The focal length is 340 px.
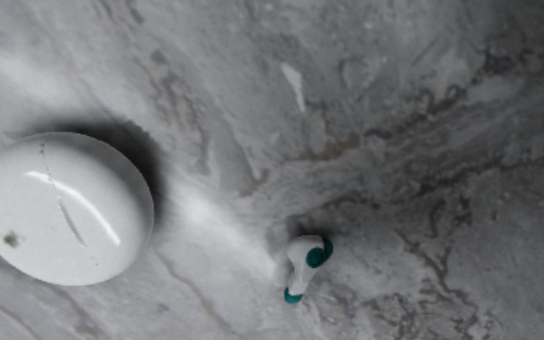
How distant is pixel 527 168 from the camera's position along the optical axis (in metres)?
0.116

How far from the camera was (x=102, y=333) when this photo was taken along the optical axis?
0.138 metres

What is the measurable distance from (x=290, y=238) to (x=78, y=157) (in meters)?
0.073

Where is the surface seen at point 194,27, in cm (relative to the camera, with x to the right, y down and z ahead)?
(-2.2, -4.1, 10.0)

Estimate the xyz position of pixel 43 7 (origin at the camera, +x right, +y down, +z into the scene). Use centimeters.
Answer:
(-6.4, -4.5, 9.8)

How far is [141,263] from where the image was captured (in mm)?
127

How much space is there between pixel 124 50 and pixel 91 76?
0.013m

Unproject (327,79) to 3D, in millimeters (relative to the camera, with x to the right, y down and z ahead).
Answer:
(17, -28, 106)

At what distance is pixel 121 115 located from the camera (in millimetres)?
109

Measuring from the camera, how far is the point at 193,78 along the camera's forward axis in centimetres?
10.5

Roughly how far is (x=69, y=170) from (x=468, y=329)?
16.1cm

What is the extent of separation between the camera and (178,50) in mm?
102

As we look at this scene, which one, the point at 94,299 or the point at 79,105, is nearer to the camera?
the point at 79,105

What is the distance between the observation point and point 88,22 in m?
0.100

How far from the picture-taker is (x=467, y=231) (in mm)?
124

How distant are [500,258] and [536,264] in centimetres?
1.5

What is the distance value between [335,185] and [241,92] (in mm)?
44

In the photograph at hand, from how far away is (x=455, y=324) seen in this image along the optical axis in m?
0.139

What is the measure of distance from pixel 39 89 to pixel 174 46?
0.144 feet
